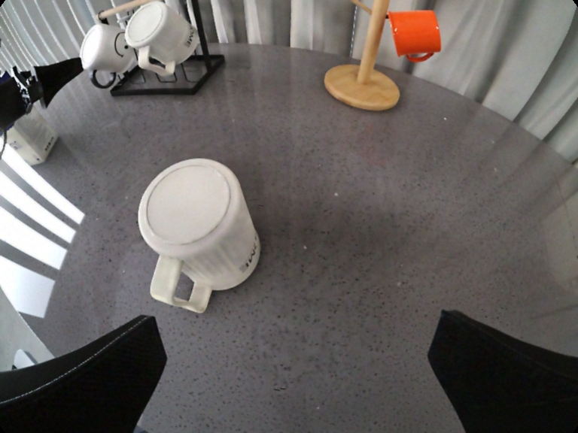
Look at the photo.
Question: What depth would a depth sensor at the camera report for the cup rack at <211, 57>? Tell me briefly.
Answer: Close to 0.410 m.

Question: What depth would a depth sensor at the camera report for the orange mug at <415, 25>? Tell me briefly.
Answer: Close to 0.221 m.

Question: What depth would a depth sensor at the camera report for pixel <115, 201>? Tell me briefly.
Answer: Close to 0.264 m.

Question: What depth would a depth sensor at the camera report for the white mug at <196, 217>? Tell me briefly.
Answer: Close to 0.146 m.

Question: What depth would a depth sensor at the camera report for the wooden mug tree at <347, 86>? Tell me briefly.
Answer: Close to 0.348 m.

Question: What depth would a depth sensor at the camera report for pixel <166, 116>? Tell me briefly.
Answer: Close to 0.335 m.

Question: Hey, which is nearer the camera, pixel <436, 416> or pixel <352, 132>? Tell me briefly.
Answer: pixel <436, 416>

